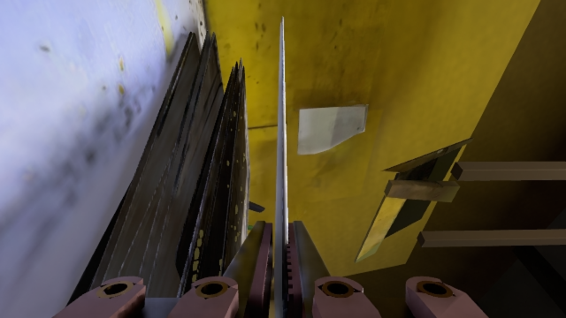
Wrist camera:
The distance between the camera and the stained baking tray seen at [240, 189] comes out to 47.3 cm.
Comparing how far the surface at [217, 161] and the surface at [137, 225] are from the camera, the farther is the surface at [217, 161].
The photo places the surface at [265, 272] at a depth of 7.0 cm.
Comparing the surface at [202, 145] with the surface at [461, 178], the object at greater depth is the surface at [461, 178].
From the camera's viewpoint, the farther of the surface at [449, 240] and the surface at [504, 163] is the surface at [449, 240].
